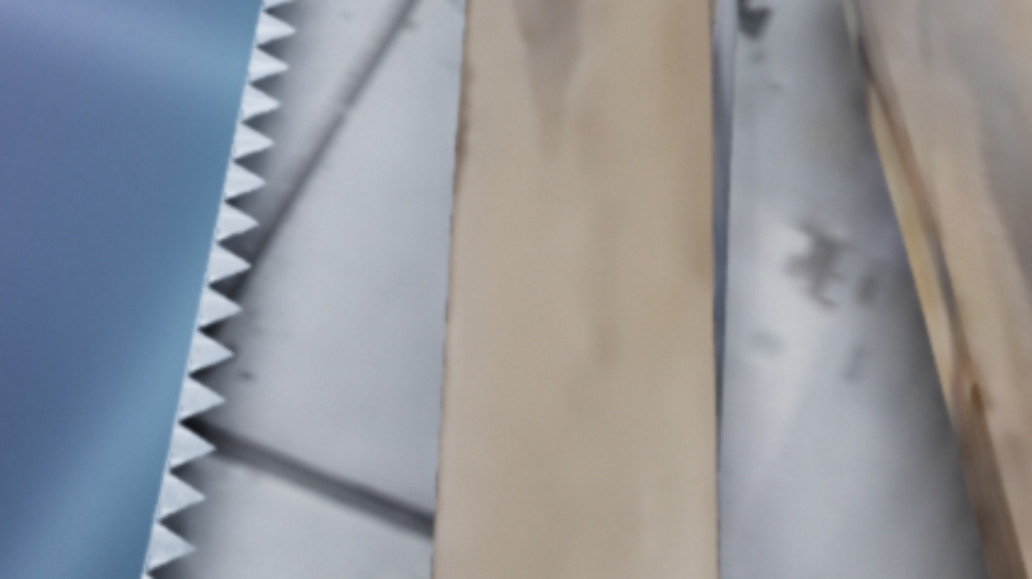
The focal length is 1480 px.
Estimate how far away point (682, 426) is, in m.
0.17
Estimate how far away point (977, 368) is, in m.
0.20
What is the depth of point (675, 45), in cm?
18.9
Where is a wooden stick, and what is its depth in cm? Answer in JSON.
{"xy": [578, 3], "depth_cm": 19.3}
